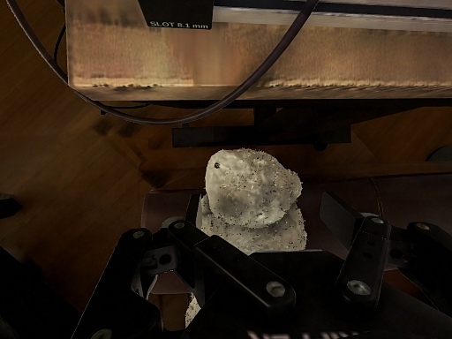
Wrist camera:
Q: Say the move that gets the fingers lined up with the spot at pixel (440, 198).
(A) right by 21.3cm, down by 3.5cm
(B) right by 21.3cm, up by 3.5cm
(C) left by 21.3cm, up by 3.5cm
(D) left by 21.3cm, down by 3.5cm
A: A
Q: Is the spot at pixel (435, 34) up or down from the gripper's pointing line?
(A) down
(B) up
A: B
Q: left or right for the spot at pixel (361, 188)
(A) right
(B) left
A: A
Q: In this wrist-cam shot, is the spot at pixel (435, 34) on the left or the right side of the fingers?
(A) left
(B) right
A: B
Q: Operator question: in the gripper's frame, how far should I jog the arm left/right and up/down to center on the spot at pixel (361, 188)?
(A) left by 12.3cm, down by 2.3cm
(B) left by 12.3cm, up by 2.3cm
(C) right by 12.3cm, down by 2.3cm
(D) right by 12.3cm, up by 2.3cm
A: C
